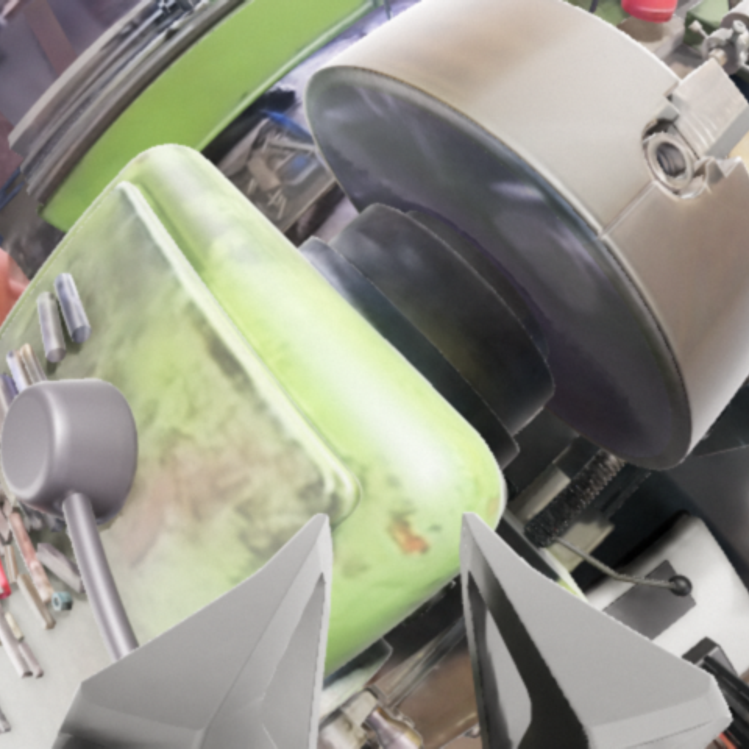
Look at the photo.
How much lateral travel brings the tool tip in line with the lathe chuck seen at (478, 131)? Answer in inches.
I'd say 1.3 in to the right.
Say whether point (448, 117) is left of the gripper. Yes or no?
No.
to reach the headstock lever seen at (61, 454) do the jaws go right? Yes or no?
No.
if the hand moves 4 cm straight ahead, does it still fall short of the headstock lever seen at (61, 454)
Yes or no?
Yes.
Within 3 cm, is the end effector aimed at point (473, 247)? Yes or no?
No.
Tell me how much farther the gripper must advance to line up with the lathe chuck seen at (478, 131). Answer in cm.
10.5 cm in the pointing direction.
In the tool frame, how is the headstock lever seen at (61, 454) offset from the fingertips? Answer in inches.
It's 5.8 in to the left, 0.7 in down and 2.1 in forward in the gripper's frame.
